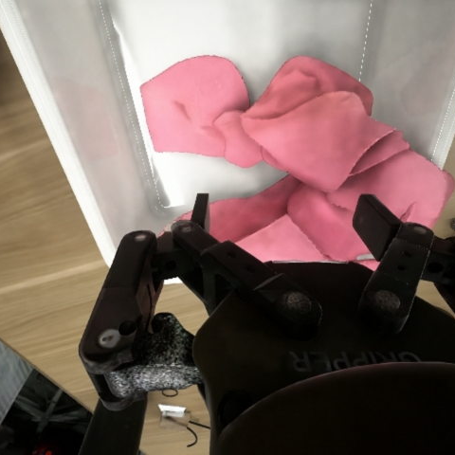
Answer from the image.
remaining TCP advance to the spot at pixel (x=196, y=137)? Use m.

approximately 0.112 meters

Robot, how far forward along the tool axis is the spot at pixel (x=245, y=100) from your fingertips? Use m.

approximately 0.109 meters

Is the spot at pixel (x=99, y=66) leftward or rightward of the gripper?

left

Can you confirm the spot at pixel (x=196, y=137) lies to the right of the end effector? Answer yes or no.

no

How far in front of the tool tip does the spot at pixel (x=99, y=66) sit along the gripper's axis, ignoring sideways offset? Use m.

approximately 0.096 meters

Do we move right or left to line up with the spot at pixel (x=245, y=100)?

left

